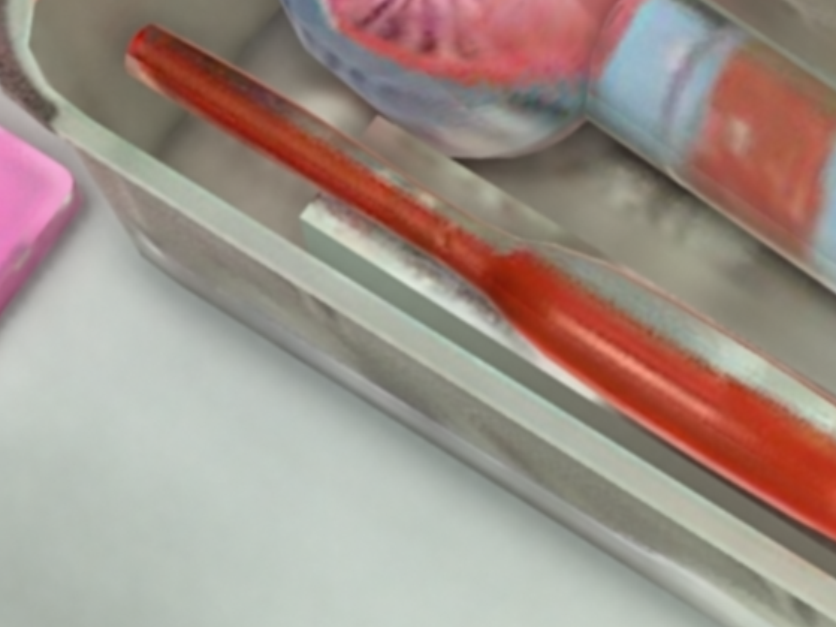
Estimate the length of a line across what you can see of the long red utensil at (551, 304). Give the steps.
True span ~ 1.9 cm
Endpoints: (528, 341), (583, 254)
Span in the image = sqrt((583 - 528)**2 + (341 - 254)**2) = 103 px
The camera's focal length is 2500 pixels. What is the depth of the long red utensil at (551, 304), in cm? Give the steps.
Depth = focal length * true span / span in the image = 2500 * 1.9 / 103 = 46.1 cm
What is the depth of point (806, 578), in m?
0.415
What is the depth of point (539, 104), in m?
0.501
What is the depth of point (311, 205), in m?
0.479
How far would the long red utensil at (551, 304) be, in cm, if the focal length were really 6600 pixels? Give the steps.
Depth = focal length * true span / span in the image = 6600 * 1.9 / 103 = 121.7 cm
